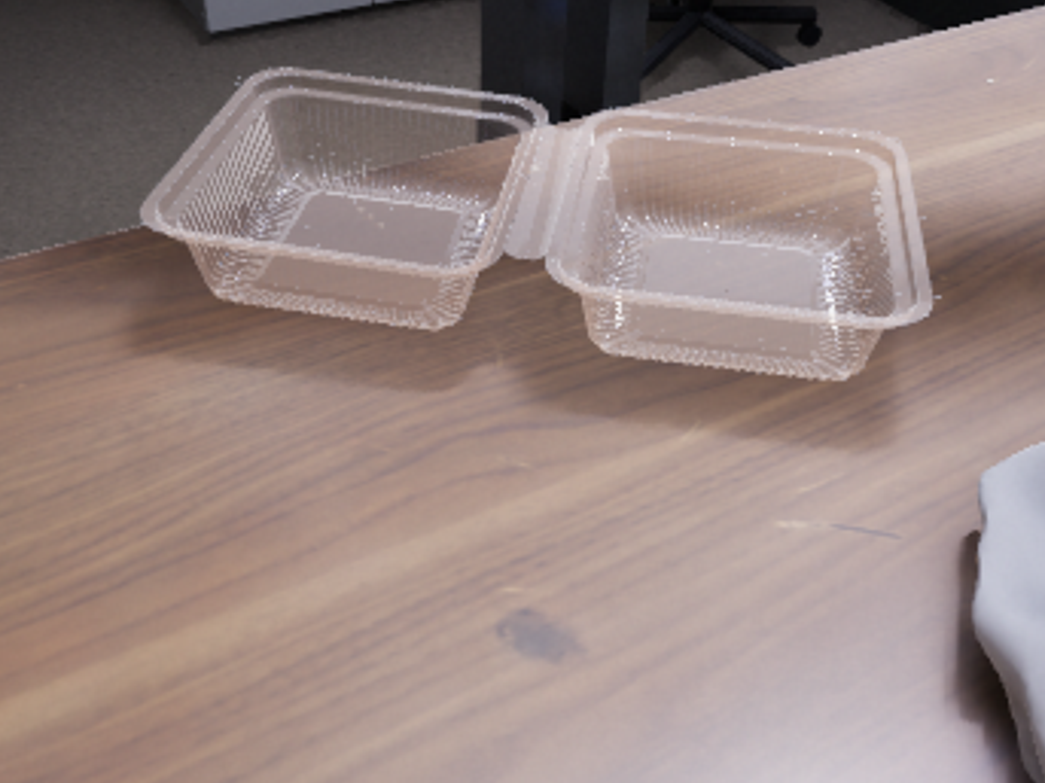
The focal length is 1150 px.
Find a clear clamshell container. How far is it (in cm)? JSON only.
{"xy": [650, 242], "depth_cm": 48.9}
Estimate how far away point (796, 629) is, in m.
0.335
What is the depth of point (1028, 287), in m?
0.478
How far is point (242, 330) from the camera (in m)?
0.434
